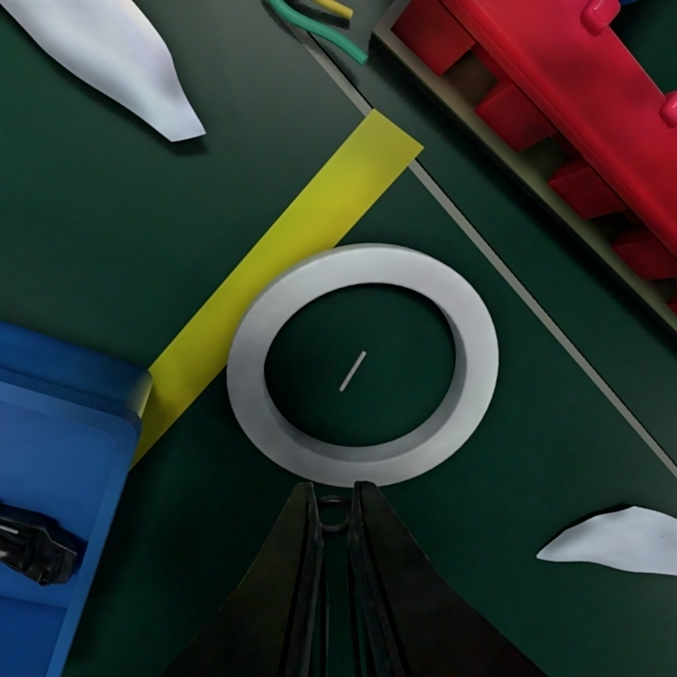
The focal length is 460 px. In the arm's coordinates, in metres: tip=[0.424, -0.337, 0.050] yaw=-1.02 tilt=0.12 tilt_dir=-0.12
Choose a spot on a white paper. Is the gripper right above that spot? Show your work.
White paper: pixel (645, 551)
Going straight down, the gripper lands at: (305, 347)
Offset right in the image ≈ 0.165 m
Offset up in the image ≈ -0.119 m
Image right, in the arm's axes = (cos(yaw), sin(yaw)) = (cos(-1.02), sin(-1.02)) = (0.523, -0.852)
Image up, in the arm's axes = (-sin(yaw), cos(yaw)) = (0.852, 0.523)
Move = offset right × image right + offset up × image up = 0.165 × (0.523, -0.852) + (-0.119) × (0.852, 0.523) = (-0.015, -0.203) m
Goal = tip + move = (0.424, -0.337) + (-0.015, -0.203) = (0.409, -0.540) m
Length of the move = √((-0.015)² + (-0.203)²) = 0.204 m
Lined up (within 0.02 m)? 0.204 ≥ 0.02, so no
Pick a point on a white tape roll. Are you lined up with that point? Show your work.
White tape roll: pixel (317, 457)
Going straight down, the gripper lands at: (305, 347)
Offset right in the image ≈ 0.001 m
Offset up in the image ≈ -0.042 m
Image right, in the arm's axes = (cos(yaw), sin(yaw)) = (cos(-1.02), sin(-1.02)) = (0.523, -0.852)
Image up, in the arm's axes = (-sin(yaw), cos(yaw)) = (0.852, 0.523)
Move = offset right × image right + offset up × image up = 0.001 × (0.523, -0.852) + (-0.042) × (0.852, 0.523) = (-0.035, -0.023) m
Goal = tip + move = (0.424, -0.337) + (-0.035, -0.023) = (0.389, -0.360) m
Length of the move = √((-0.035)² + (-0.023)²) = 0.042 m
Lined up (within 0.02 m)? 0.042 ≥ 0.02, so no
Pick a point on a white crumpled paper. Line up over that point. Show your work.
White crumpled paper: pixel (115, 57)
Going straight down, the gripper lands at: (305, 347)
Offset right in the image ≈ -0.051 m
Offset up in the image ≈ 0.097 m
Image right, in the arm's axes = (cos(yaw), sin(yaw)) = (cos(-1.02), sin(-1.02)) = (0.523, -0.852)
Image up, in the arm's axes = (-sin(yaw), cos(yaw)) = (0.852, 0.523)
Move = offset right × image right + offset up × image up = -0.051 × (0.523, -0.852) + 0.097 × (0.852, 0.523) = (0.056, 0.094) m
Goal = tip + move = (0.424, -0.337) + (0.056, 0.094) = (0.480, -0.243) m
Length of the move = √(0.056² + 0.094²) = 0.109 m
Lined up to begin with (within 0.02 m)? 0.109 ≥ 0.02, so no
